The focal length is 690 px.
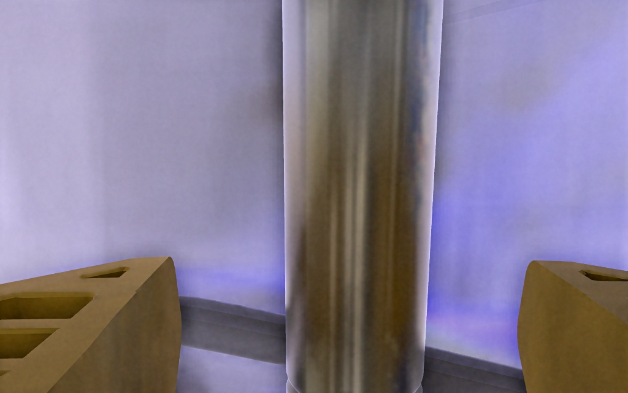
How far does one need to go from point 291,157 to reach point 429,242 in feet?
0.075

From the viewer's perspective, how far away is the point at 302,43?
8.5 cm

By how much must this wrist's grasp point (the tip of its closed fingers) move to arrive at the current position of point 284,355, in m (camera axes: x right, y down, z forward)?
(-0.010, 0.010, 0.008)

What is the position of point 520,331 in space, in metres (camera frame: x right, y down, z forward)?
(0.030, 0.020, 0.101)

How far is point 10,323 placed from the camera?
65 mm

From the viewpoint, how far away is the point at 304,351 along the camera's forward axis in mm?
97

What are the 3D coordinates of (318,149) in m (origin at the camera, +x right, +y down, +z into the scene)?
(0.001, -0.006, 0.087)

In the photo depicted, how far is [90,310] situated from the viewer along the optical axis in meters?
0.069

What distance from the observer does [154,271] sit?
8.6cm

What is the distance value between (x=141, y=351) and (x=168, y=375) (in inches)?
0.67

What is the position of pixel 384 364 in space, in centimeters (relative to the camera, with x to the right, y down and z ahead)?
(1.0, 2.3, 9.4)

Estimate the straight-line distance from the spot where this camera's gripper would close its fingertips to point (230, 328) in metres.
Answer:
0.020

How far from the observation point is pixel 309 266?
92 millimetres

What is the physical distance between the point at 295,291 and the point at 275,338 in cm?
1.7

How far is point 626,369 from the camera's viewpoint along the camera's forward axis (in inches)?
2.55

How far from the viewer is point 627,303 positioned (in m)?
0.072

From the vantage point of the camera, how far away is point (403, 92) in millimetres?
84

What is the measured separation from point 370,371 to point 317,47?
0.044 m

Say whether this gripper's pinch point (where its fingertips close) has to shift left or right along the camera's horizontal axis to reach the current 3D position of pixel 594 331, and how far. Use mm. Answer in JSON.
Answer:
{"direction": "right", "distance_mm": 24}
